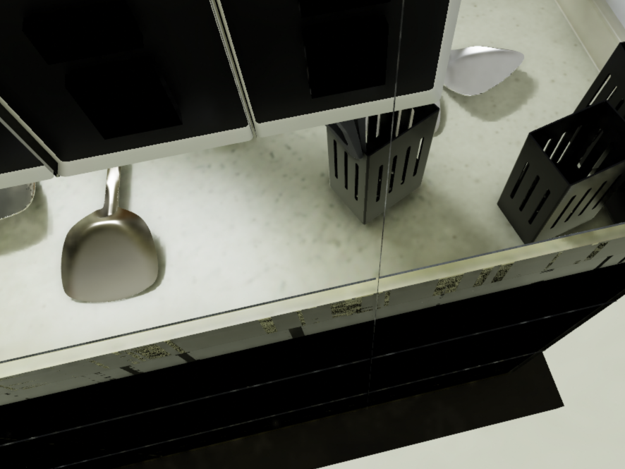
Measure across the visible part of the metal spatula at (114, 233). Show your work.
Real span ~ 8.7 cm
Endpoints: (63, 245), (147, 226)
Span in the image = sqrt((147 - 63)**2 + (245 - 226)**2) = 86 px
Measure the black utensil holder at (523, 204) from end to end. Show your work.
Real span ~ 14.2 cm
Endpoints: (509, 222), (623, 118)
Span in the image = sqrt((623 - 509)**2 + (222 - 118)**2) = 154 px
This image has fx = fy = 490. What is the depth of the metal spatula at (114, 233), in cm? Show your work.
Depth = focal length * real span / span in the image = 490 * 8.7 / 86 = 49.6 cm
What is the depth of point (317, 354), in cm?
61.2
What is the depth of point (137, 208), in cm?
54.2
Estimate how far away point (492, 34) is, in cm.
64.4
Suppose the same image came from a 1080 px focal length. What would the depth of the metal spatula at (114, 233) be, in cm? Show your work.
Depth = focal length * real span / span in the image = 1080 * 8.7 / 86 = 109.3 cm
